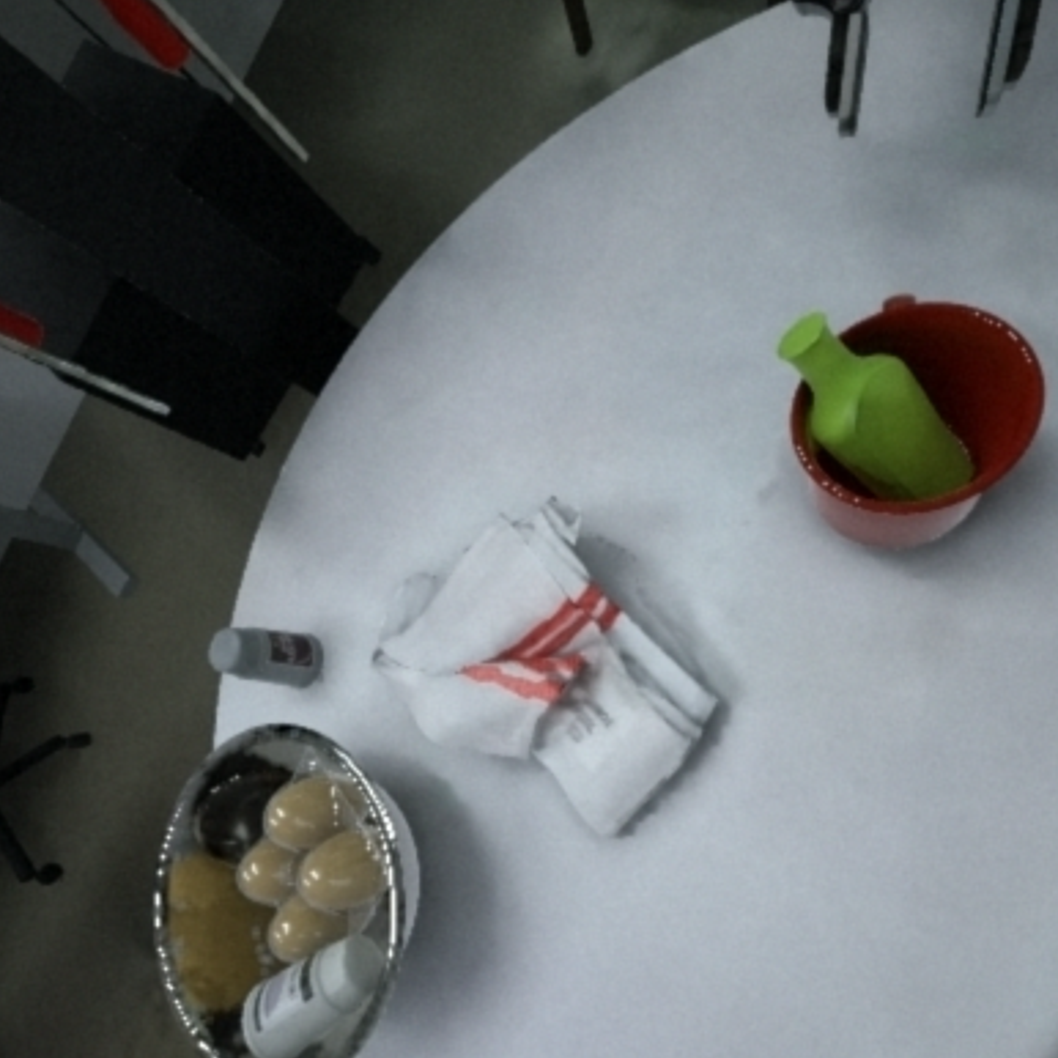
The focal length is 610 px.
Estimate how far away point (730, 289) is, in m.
0.382
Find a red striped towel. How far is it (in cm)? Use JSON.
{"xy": [519, 607], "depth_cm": 35.5}
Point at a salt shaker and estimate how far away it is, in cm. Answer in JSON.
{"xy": [305, 990], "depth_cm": 32.3}
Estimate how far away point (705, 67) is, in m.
0.416
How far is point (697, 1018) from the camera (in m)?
0.322
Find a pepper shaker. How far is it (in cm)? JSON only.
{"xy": [300, 667], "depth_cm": 45.0}
